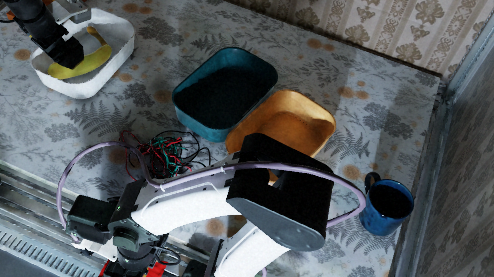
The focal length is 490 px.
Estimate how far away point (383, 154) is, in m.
1.121
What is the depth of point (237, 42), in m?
1.282
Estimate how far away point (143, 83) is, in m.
1.171
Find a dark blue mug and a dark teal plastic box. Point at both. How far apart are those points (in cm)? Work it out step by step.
Dark blue mug: at (376, 218), depth ≈ 95.0 cm
Dark teal plastic box: at (218, 99), depth ≈ 116.0 cm
Gap in the image plane ≈ 40.8 cm
Depth gap = 116.0 - 95.0 = 21.0 cm
Distance = sqrt(gap in the image plane^2 + depth gap^2) = sqrt(40.8^2 + 21.0^2) = 45.9 cm
